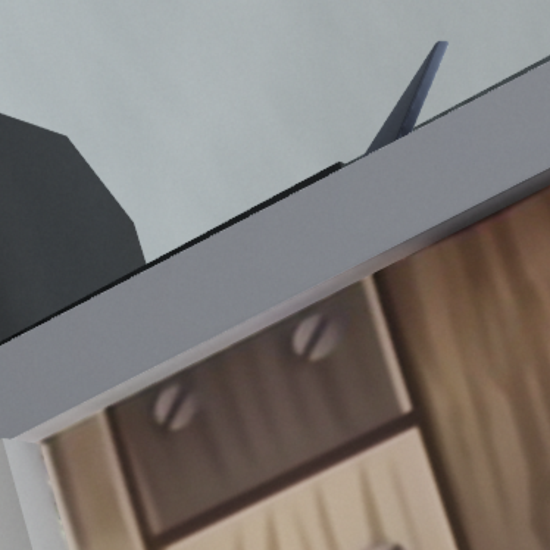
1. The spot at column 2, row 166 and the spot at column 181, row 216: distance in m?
0.8 meters
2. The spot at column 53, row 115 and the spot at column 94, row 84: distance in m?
0.1 meters
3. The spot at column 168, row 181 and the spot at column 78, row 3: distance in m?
0.2 meters
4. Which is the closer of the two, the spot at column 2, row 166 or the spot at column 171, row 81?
the spot at column 2, row 166
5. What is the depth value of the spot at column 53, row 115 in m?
3.1 meters
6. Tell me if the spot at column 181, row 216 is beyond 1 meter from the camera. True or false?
true
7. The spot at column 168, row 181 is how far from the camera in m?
3.3 meters
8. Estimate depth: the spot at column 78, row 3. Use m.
3.3 meters
